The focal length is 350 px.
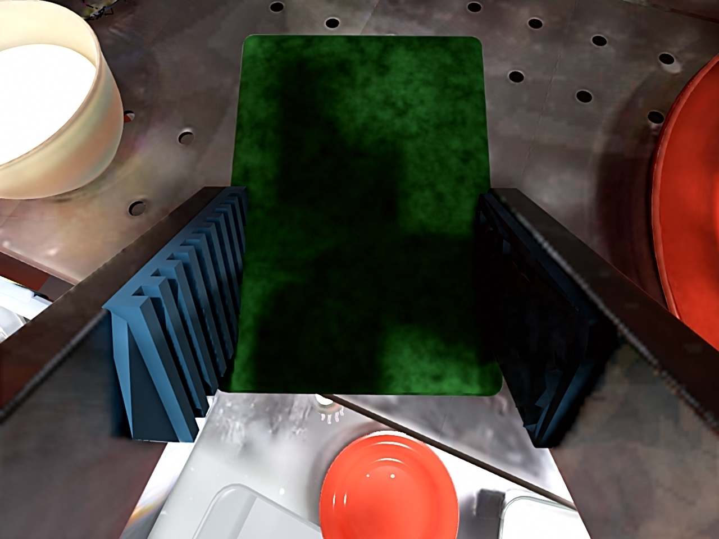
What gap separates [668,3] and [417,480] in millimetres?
551

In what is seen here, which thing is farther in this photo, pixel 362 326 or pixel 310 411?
pixel 310 411

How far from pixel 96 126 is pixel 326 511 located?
516mm

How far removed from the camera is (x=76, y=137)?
0.453 ft

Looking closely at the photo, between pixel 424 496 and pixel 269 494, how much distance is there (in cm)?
22.1

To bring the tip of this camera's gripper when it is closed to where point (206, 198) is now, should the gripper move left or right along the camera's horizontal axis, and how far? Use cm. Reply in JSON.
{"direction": "left", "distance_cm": 2.9}

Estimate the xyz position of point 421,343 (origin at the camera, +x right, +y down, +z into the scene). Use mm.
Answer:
(12, 14, 67)

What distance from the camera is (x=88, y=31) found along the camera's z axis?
5.77 inches

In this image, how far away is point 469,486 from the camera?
1.665 feet

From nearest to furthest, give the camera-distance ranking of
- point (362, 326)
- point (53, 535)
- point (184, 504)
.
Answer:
point (53, 535), point (362, 326), point (184, 504)

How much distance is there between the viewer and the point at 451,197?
73 millimetres

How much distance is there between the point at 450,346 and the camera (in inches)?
2.64

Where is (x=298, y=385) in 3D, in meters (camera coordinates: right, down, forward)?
(-0.011, 0.022, 0.066)

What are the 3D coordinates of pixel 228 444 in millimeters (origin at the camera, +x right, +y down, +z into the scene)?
(-196, 262, 529)

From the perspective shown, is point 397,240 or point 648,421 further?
point 397,240

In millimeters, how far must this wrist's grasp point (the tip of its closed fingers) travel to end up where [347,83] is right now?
35

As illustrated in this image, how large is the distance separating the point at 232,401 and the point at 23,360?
579 millimetres

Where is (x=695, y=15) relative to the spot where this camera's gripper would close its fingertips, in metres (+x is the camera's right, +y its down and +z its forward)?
(0.192, -0.139, 0.125)

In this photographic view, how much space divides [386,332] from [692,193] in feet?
0.470

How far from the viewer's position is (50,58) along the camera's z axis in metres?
0.166

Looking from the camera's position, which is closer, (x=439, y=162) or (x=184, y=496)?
(x=439, y=162)

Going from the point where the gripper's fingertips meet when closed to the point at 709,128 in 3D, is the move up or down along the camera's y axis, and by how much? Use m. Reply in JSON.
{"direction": "up", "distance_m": 0.051}

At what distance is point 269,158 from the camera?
7.5 cm

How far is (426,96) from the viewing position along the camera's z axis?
77 millimetres

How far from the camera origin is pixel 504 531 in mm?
514

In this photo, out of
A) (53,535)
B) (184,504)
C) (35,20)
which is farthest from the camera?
(184,504)

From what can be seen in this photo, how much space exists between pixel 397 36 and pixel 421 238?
0.048 m
